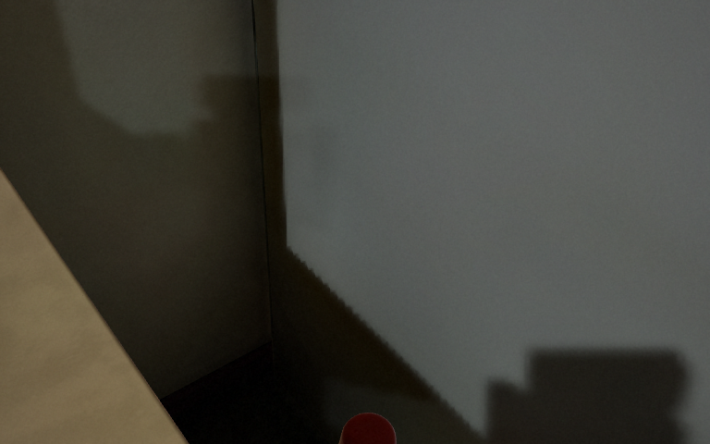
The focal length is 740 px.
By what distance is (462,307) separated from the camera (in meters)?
0.686

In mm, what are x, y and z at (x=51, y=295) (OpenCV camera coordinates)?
(-118, 29, 290)

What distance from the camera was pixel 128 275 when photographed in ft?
2.921

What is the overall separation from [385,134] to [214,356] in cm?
53.6

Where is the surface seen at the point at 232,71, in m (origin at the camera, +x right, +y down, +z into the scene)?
(-0.135, -0.166, 0.823)

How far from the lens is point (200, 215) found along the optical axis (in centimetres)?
90.9

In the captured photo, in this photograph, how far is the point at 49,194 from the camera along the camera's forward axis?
0.765 meters

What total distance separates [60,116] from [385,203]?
328 mm

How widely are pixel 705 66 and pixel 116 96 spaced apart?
555 mm

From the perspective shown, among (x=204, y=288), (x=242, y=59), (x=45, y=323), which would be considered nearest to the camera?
(x=45, y=323)

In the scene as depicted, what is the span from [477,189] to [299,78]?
25.4 centimetres

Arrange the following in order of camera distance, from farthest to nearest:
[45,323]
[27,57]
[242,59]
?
[242,59]
[27,57]
[45,323]

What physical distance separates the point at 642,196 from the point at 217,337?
71.9 centimetres

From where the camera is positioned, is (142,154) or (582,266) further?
(142,154)

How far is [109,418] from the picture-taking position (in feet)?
0.813

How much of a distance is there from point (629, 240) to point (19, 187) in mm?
572

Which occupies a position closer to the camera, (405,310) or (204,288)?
(405,310)

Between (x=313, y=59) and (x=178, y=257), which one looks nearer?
(x=313, y=59)

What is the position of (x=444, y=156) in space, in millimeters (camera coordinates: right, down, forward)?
(75, -55, 622)

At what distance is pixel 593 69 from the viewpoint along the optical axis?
467mm

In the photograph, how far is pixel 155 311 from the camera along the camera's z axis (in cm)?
95.2

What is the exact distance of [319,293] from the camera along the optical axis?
3.050 ft

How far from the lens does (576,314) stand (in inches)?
22.28
